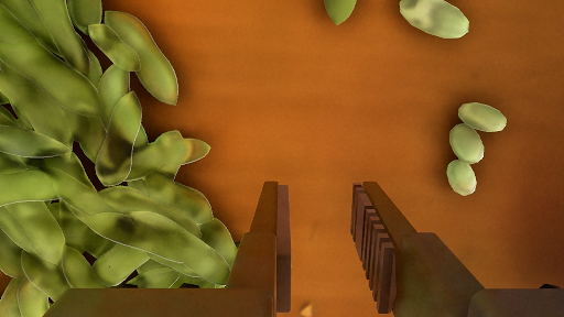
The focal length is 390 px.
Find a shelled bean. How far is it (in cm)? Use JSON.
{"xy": [451, 22], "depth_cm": 12.8}
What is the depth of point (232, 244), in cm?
15.6
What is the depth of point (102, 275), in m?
0.15
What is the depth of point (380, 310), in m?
0.08
